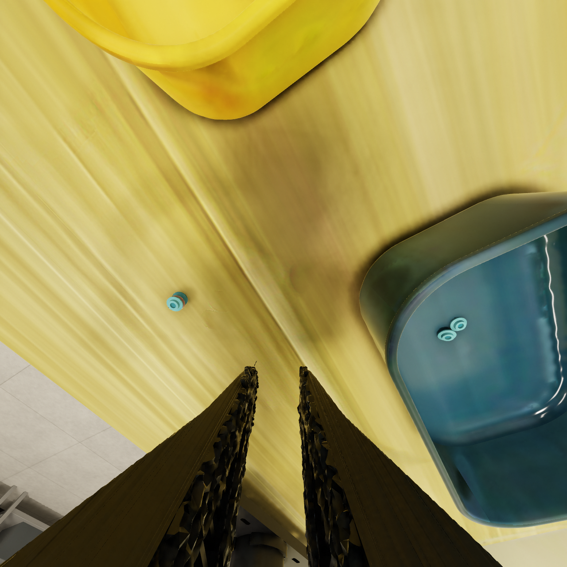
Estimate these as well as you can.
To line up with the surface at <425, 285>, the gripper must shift right.
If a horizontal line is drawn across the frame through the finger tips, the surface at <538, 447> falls below it.
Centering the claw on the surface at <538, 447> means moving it 21.3 cm to the right and 11.3 cm down.
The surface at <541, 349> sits 21.6 cm from the gripper's fingertips.
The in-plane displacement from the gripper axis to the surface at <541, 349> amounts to 20.3 cm to the right and 3.0 cm down.
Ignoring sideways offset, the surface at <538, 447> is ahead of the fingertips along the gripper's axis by 4.7 cm.
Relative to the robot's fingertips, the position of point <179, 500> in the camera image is lower.
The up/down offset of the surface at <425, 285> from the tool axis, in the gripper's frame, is 4.3 cm up.
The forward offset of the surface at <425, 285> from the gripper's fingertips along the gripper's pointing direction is 0.7 cm.
